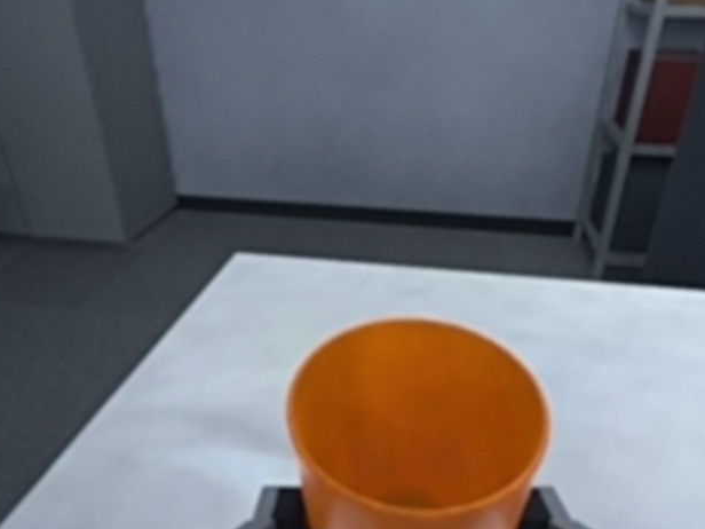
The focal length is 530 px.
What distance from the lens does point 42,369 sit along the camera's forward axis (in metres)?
1.60

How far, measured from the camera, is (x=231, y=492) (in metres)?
0.34

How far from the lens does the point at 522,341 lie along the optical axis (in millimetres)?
479

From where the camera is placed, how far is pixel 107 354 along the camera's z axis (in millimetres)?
1656

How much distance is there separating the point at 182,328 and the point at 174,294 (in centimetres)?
153.7

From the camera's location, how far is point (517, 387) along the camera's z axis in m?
0.14

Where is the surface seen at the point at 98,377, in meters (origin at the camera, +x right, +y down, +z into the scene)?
(-0.735, 0.328, 1.561)

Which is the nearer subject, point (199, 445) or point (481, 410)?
point (481, 410)

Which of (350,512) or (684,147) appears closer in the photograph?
(350,512)

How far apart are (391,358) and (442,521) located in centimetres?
6.3

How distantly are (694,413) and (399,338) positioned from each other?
1.160 ft

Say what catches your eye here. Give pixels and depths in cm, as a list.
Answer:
- orange cup (457, 466): 17.5 cm

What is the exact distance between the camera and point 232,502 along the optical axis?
1.106 ft

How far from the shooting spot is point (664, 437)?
1.235 feet

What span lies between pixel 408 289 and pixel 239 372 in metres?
0.20

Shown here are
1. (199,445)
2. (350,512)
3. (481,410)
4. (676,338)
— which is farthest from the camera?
(676,338)

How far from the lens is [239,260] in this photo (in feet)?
2.06

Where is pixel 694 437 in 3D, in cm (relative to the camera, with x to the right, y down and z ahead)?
(24.7, 12.6, 37.6)
